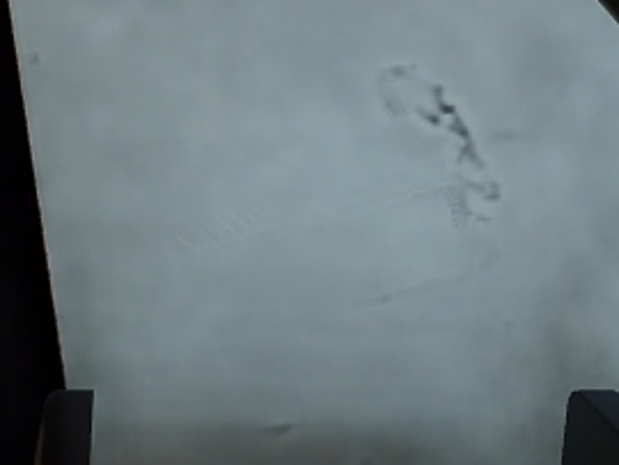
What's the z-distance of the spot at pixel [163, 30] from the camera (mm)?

154 mm

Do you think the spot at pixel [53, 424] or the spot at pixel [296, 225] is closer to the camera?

The spot at pixel [53, 424]

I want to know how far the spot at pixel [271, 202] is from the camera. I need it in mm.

166 mm

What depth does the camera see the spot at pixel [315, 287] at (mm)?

172 mm

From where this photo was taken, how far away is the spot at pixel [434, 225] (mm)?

171 mm

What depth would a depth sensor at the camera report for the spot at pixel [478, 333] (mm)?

179 mm

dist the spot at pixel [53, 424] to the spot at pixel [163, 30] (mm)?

58 mm

